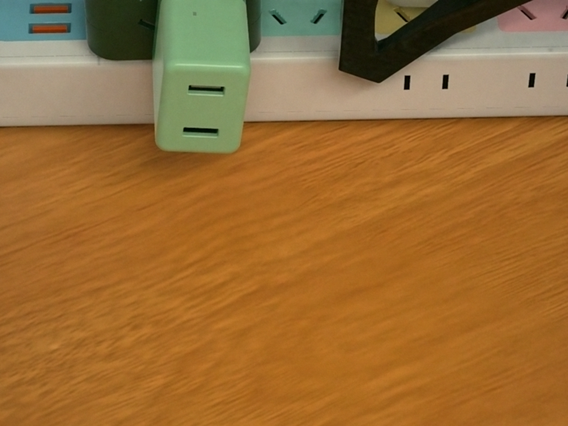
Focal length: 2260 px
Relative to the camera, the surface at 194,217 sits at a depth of 72.5 cm.
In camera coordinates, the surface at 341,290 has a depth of 70.3 cm.
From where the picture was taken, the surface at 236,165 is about 74.3 cm away.
